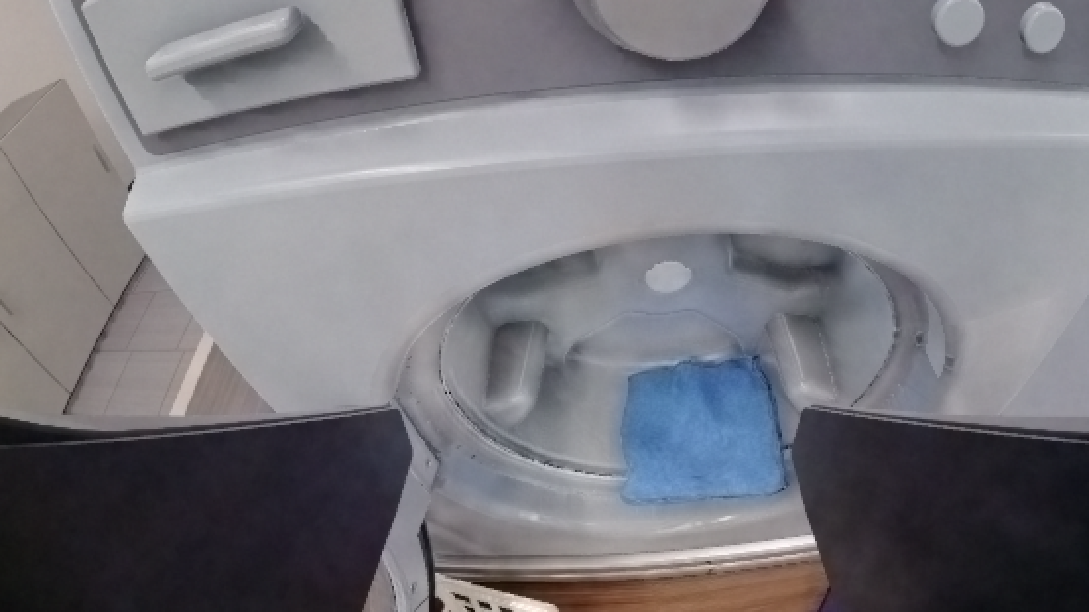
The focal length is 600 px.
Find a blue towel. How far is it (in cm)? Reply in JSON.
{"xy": [666, 437], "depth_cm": 37.6}
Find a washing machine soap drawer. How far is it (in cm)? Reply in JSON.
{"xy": [209, 54], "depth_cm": 11.9}
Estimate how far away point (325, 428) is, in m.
0.065
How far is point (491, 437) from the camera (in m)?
0.331
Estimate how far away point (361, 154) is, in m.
0.155
